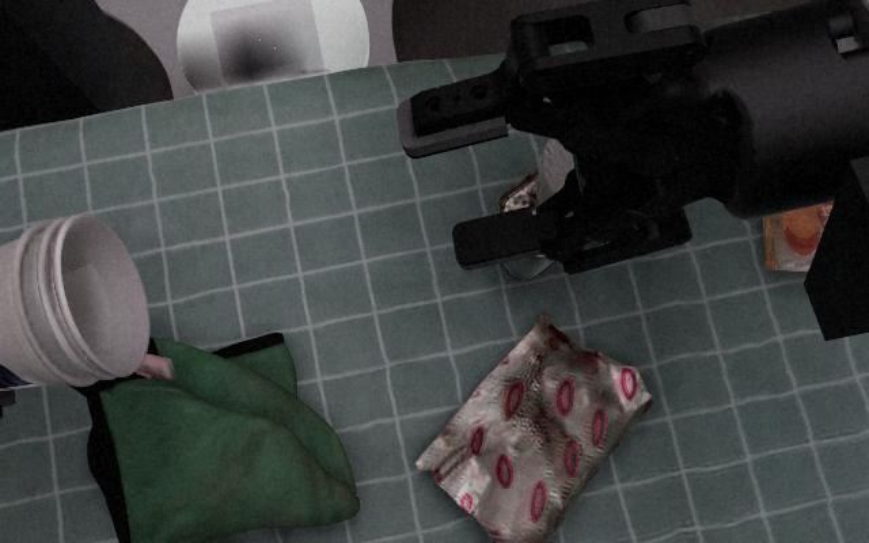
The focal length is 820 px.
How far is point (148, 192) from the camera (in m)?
0.611
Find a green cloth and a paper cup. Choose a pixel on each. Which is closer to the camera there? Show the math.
Green cloth: at (163, 440), depth ≈ 49.9 cm
Paper cup: at (72, 249), depth ≈ 37.7 cm
Compare the depths: 37.7 < 49.9
Answer: paper cup
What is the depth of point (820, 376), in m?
0.592
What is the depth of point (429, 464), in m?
0.557
